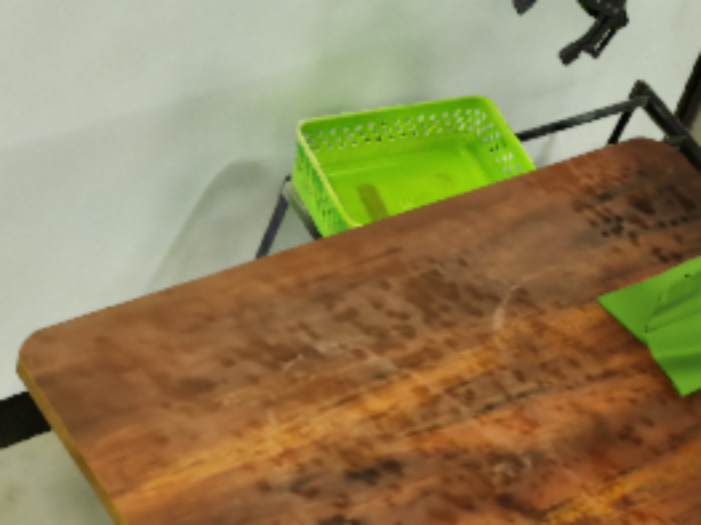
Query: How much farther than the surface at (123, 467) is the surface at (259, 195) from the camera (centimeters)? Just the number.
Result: 87
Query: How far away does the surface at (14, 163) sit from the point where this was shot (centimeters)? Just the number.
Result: 213
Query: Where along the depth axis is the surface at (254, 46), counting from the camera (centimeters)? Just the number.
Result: 223
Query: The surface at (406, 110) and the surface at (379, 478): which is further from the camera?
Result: surface at (406, 110)
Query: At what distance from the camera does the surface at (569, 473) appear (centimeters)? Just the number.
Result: 166
